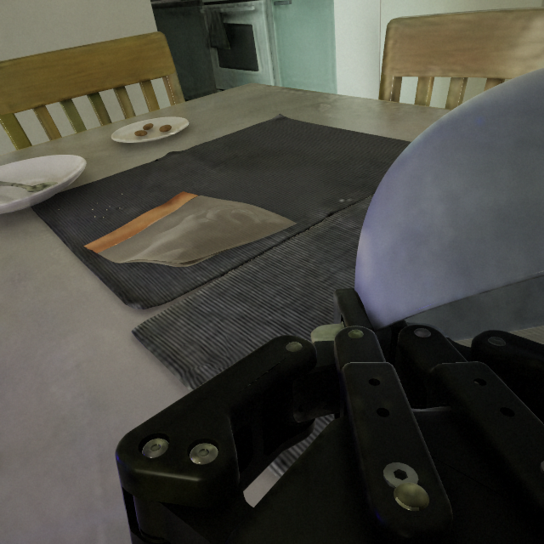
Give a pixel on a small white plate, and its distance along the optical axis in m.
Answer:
(128, 137), 0.780 m

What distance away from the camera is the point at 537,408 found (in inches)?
4.63

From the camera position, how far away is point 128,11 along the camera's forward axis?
5.186 ft

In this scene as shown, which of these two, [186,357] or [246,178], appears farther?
[246,178]

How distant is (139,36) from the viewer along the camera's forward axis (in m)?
1.004

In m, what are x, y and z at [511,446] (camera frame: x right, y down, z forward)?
(0.041, 0.030, 0.075)

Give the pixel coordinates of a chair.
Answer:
(99,73)

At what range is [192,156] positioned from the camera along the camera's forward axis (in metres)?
0.656

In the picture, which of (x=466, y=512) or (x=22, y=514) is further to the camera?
(x=22, y=514)

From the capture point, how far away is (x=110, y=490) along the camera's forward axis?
0.755ft

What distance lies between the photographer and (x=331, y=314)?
320 mm

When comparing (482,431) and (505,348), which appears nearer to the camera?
(482,431)

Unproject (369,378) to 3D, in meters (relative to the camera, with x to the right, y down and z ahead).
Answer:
(0.021, 0.023, 0.095)

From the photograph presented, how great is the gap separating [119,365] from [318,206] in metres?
0.263

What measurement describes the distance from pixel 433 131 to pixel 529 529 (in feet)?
0.367

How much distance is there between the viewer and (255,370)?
10.8 centimetres

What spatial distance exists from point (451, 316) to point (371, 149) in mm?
411

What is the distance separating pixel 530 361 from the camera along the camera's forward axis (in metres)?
0.109

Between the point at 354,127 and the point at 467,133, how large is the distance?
0.594m
